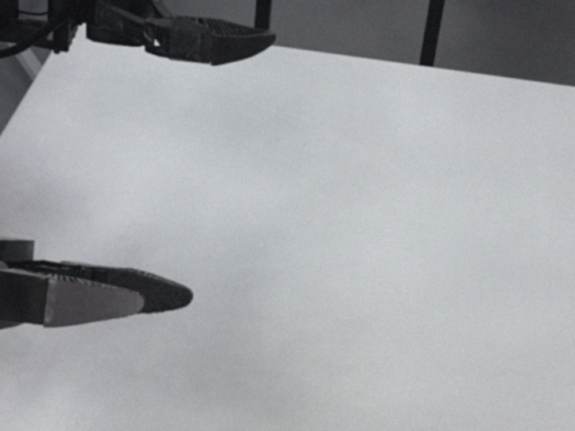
Of the point at (x=256, y=173) and the point at (x=560, y=413), the more distant from the viewpoint is the point at (x=256, y=173).
Measured from the camera, the point at (x=127, y=232) is 41.9 inches away.
The camera sees the point at (x=370, y=271) at a depth of 41.2 inches.
The point at (x=320, y=169) lies at a distance from the point at (x=256, y=173) of about 2.4 inches.
